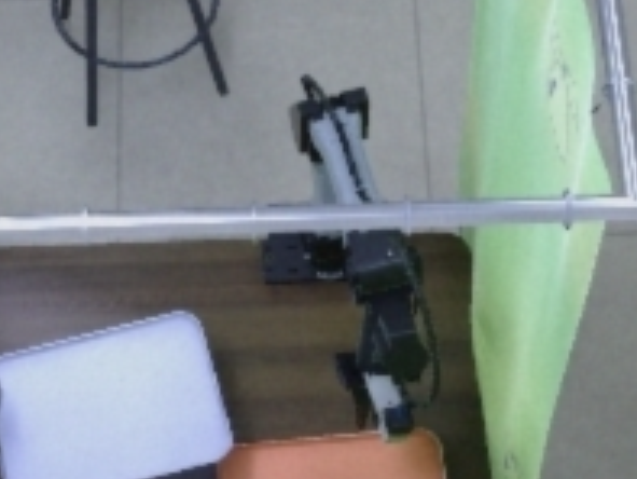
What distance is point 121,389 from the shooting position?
8.864 feet

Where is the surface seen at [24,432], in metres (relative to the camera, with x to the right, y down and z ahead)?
(-0.395, 0.258, 2.672)

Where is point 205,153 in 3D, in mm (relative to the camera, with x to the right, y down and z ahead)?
(-222, -168, 3916)

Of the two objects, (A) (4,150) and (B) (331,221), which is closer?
(B) (331,221)

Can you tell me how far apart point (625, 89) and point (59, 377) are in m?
1.22

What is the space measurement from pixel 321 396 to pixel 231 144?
3.790ft

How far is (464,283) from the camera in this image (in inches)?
115.96

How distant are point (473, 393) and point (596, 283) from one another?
0.97 metres

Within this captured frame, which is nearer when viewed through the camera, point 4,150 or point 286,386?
point 286,386

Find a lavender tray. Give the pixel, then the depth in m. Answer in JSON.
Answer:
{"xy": [72, 415], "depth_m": 2.684}

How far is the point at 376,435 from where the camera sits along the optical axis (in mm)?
2790

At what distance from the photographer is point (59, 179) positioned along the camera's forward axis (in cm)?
389.0

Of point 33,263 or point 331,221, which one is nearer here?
point 331,221

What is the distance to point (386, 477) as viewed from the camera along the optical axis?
9.086ft

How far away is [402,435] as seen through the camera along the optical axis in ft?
8.16

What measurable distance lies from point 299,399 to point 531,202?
4.113ft

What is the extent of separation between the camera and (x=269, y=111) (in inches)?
155.92

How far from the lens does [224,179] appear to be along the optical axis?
388.7 cm
